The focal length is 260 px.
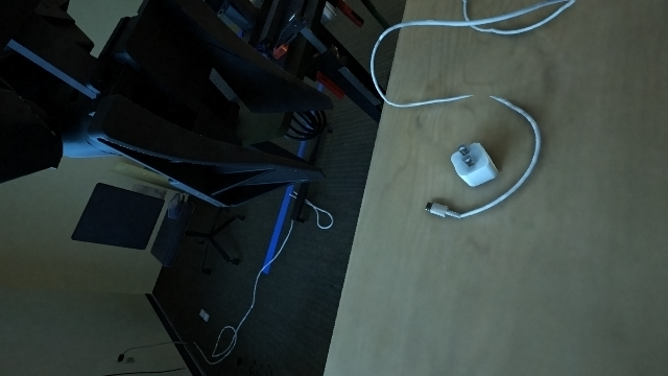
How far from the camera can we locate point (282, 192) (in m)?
1.88

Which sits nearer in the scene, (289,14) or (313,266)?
(289,14)

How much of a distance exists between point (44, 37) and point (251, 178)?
125 mm

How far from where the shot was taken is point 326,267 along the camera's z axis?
1352 millimetres

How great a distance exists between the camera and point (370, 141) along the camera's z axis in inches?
56.69

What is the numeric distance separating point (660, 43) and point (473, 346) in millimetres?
261

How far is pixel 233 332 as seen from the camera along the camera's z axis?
1718 millimetres

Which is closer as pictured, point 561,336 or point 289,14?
point 561,336

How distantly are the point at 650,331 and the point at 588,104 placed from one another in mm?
158

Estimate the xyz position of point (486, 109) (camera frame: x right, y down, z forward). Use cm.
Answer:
(15.3, -7.9, 25.5)

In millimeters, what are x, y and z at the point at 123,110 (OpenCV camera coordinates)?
(-95, -35, 115)

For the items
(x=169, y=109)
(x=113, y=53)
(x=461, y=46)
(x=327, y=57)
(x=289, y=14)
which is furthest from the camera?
(x=289, y=14)

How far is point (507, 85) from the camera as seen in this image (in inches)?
9.80

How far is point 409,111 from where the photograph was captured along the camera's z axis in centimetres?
32.2

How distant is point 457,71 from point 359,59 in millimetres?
1663

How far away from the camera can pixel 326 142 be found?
1.72m

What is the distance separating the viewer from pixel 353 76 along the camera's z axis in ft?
1.83
